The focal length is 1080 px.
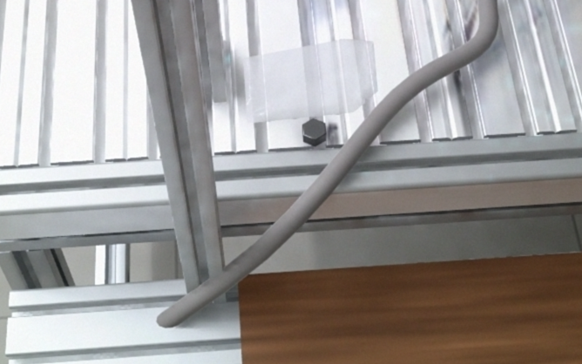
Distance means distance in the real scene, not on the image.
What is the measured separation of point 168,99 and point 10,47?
0.289 m

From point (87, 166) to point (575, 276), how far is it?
39.1 cm

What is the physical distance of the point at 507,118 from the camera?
819mm

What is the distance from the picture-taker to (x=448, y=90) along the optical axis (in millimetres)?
833

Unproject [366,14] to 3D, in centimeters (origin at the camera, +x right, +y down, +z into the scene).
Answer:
(6.1, -13.5, 87.3)

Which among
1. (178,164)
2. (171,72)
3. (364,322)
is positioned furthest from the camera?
(364,322)

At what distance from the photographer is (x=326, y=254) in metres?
1.603

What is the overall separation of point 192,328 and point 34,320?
123 mm

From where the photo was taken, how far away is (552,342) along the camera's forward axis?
830mm

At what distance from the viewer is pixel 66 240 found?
0.841 meters

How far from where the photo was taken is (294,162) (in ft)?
2.619

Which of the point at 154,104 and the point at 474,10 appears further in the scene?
the point at 474,10

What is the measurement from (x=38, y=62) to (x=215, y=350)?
0.263m

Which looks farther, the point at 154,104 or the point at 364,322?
the point at 364,322

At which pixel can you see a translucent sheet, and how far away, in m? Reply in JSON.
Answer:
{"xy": [347, 85], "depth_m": 0.822}

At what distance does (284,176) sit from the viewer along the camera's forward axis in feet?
2.645

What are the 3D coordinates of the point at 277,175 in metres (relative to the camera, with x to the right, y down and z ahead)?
(-0.010, -0.005, 0.807)

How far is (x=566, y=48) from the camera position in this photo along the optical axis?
856 mm

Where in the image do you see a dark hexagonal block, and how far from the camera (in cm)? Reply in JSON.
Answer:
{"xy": [319, 131], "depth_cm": 80.0}
